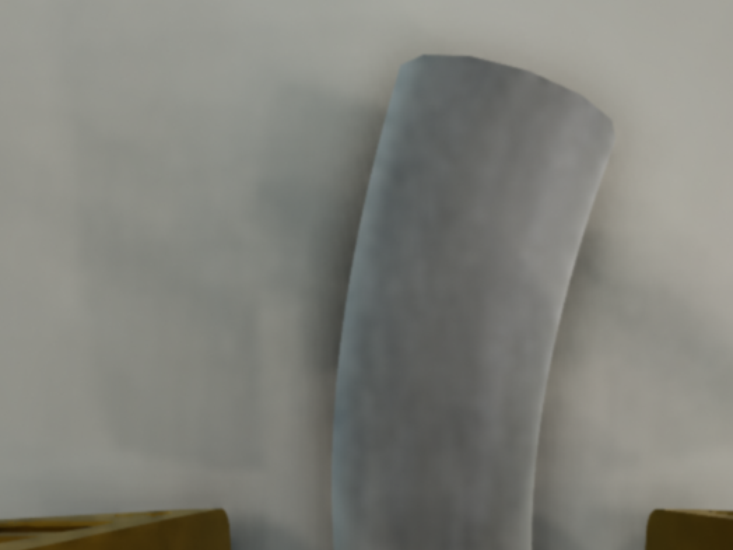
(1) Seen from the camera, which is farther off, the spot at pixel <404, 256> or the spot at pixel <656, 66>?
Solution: the spot at pixel <656, 66>
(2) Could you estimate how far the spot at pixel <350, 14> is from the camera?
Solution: about 9 cm
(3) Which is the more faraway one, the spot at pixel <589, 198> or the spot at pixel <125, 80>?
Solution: the spot at pixel <125, 80>
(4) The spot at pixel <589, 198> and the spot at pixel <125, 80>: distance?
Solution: about 7 cm
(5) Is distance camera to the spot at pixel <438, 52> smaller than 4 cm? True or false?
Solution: false
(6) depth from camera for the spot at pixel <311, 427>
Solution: about 9 cm
